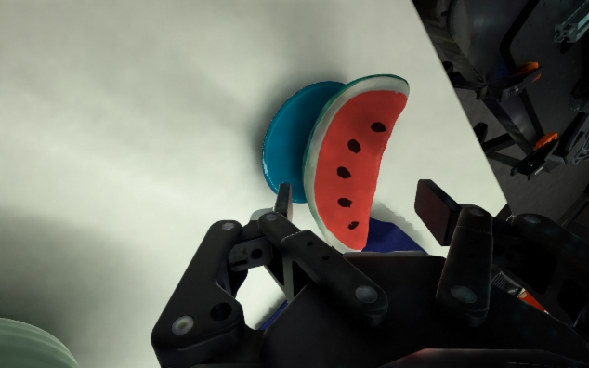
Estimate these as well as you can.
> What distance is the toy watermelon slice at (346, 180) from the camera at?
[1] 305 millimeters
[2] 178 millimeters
[2]
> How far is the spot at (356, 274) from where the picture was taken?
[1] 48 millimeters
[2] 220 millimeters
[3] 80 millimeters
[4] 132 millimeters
[3]
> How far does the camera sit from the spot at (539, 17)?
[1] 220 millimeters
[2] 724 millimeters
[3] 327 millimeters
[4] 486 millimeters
[3]
